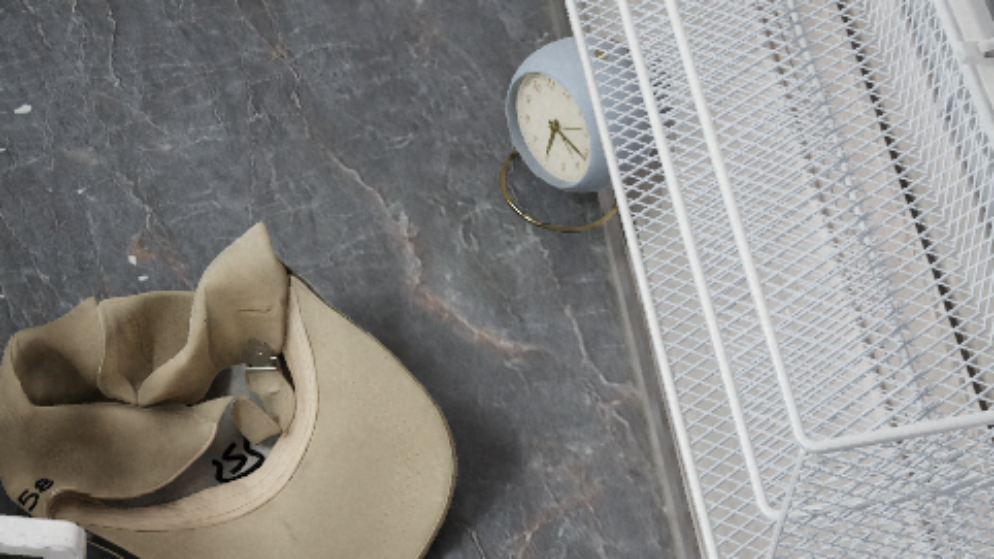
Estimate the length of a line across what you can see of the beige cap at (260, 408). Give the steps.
Real size ≈ 17.2 cm
Endpoints: (113, 554), (351, 319)
Apparent size = √((351 − 113)² + (554 − 319)²) = 334 px
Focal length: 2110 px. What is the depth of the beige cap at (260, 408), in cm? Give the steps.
Depth = focal length × real size ÷ apparent size = 2110 × 17.2 ÷ 334 = 108.7 cm
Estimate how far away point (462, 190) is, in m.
1.24
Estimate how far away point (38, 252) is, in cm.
116.1
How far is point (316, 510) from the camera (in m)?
1.06
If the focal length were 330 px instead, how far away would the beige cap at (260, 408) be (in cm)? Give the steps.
Depth = focal length × real size ÷ apparent size = 330 × 17.2 ÷ 334 = 17.0 cm
